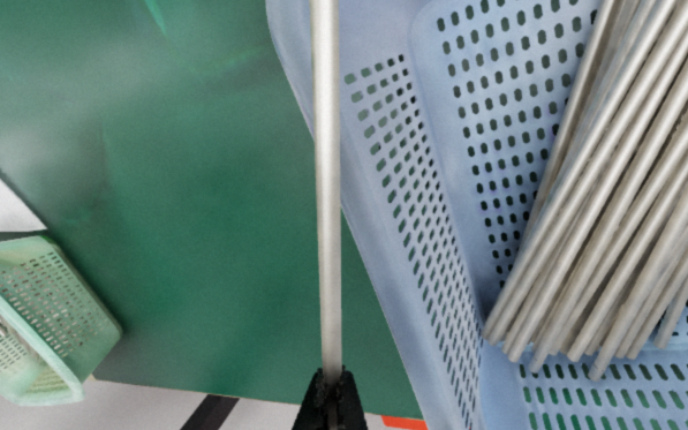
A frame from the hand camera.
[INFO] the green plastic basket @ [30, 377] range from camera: 50.6 centimeters.
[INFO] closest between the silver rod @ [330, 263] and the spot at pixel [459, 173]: The silver rod @ [330, 263].
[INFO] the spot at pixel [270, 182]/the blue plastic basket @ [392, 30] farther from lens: The spot at pixel [270, 182].
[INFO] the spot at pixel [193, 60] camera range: 23.8 centimeters.
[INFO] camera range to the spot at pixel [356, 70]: 13.1 centimeters.
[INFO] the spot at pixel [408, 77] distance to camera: 17.5 centimeters.
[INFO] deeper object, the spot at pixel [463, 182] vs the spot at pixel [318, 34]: The spot at pixel [463, 182].
